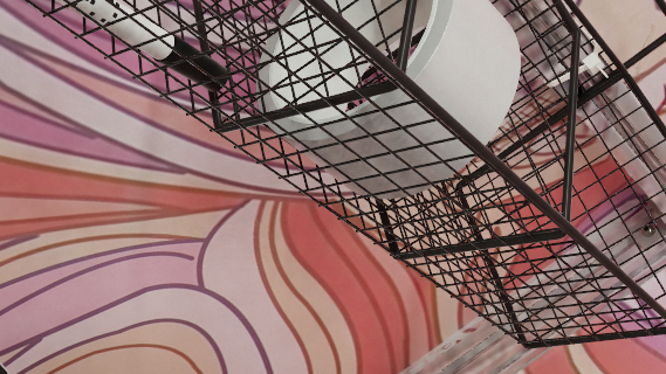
<question>Figure out whether the surface at column 393, row 138 or the surface at column 336, row 291 is nearer the camera. Tell me briefly.</question>
<answer>The surface at column 393, row 138, it seems.</answer>
<question>how far apart the surface at column 393, row 138 and the surface at column 411, row 368
Use centimeters. Tell me briefly.</question>
<answer>roughly 43.3 cm</answer>
<question>Using depth, how far is the surface at column 336, row 291 from the surface at column 61, row 196, in centimeters? Tell me briefly.</question>
<answer>Estimated: 20.9 cm.</answer>
<question>how far away is the surface at column 466, row 115 from the camera in this shot
Use centimeters. Tell me briefly.</question>
<answer>Looks like 35.3 cm.</answer>
<question>What's the distance from my viewpoint to the surface at column 377, row 163, in centimeters? Tell me briefly.</question>
<answer>About 35.8 cm from the camera.</answer>
